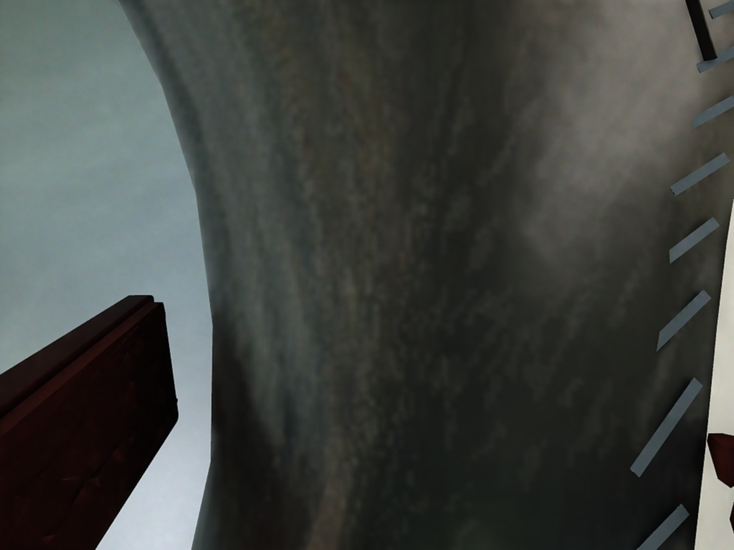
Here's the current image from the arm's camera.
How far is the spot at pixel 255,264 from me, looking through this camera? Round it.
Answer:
Roughly 0.05m
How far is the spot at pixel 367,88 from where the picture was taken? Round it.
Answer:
Roughly 0.05m
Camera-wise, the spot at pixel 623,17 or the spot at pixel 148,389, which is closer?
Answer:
The spot at pixel 623,17
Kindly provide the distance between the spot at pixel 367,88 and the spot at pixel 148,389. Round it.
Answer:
Roughly 0.05m
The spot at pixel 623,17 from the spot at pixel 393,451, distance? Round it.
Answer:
Roughly 0.05m
